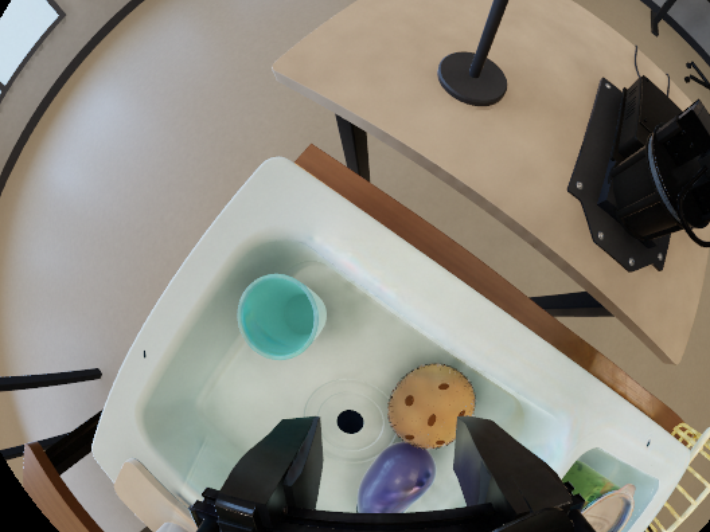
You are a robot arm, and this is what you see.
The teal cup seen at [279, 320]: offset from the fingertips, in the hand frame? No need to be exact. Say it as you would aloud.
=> Seven centimetres to the left; three centimetres up; eight centimetres forward.
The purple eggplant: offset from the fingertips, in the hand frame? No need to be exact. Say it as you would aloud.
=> Zero centimetres to the right; six centimetres down; four centimetres forward.
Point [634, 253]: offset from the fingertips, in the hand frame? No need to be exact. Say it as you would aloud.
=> Twenty-six centimetres to the right; seven centimetres up; fourteen centimetres forward.
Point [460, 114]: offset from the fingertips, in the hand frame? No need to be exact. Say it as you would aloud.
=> Eight centimetres to the right; twenty centimetres up; seventeen centimetres forward.
